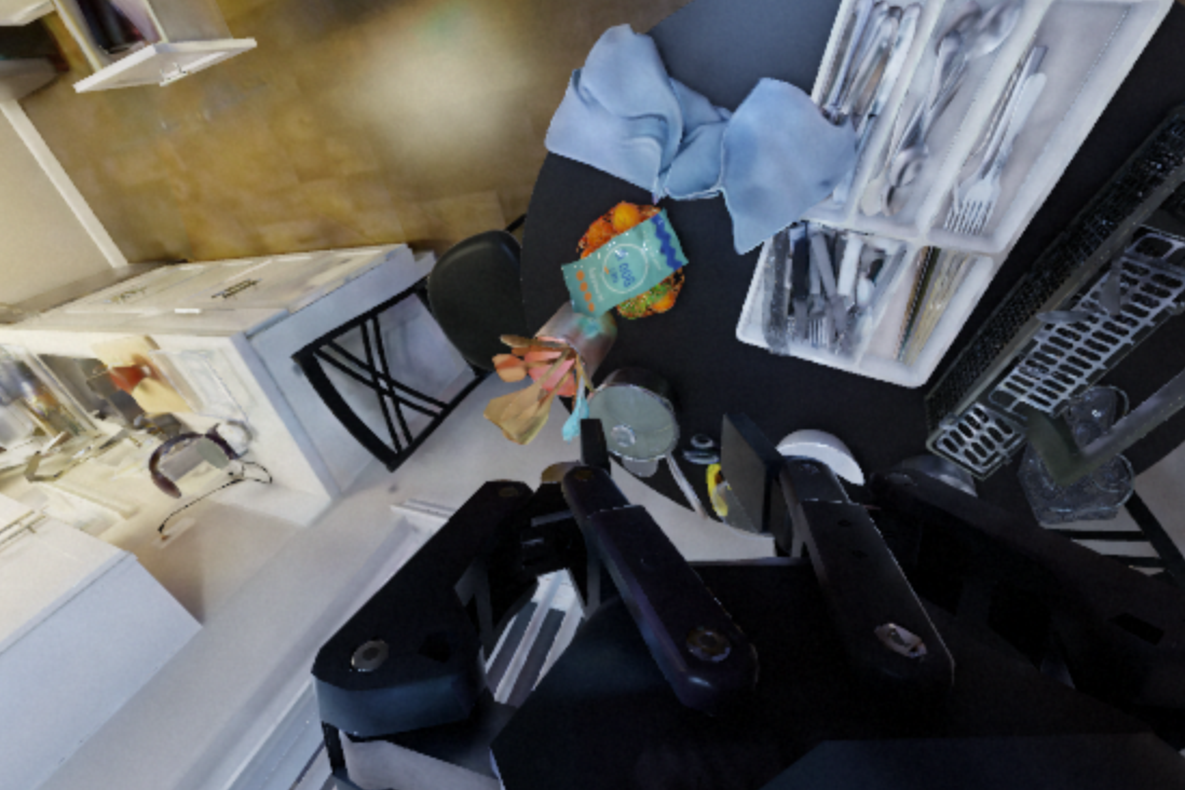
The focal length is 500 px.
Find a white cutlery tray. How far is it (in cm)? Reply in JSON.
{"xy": [1106, 16], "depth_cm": 52.3}
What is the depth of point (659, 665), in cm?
6.9
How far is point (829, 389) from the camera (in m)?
0.883
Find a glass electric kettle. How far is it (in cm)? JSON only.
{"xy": [210, 460], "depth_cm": 162.6}
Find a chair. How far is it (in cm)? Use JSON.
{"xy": [475, 294], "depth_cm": 147.3}
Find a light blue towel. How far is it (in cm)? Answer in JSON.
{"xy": [631, 80], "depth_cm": 71.2}
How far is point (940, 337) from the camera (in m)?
0.737
